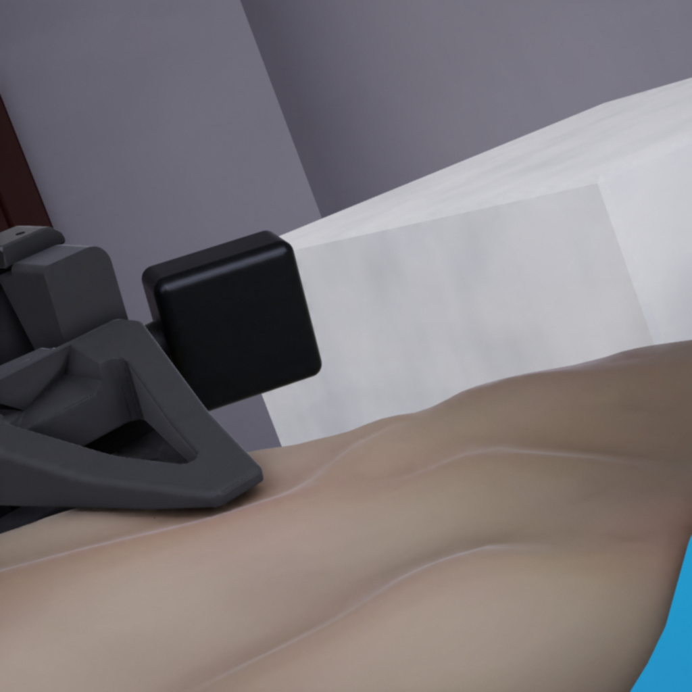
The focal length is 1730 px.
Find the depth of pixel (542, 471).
Approximately 35.3 cm

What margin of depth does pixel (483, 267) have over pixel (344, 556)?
Approximately 55.4 cm

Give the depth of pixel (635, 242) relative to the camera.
Approximately 79.1 cm

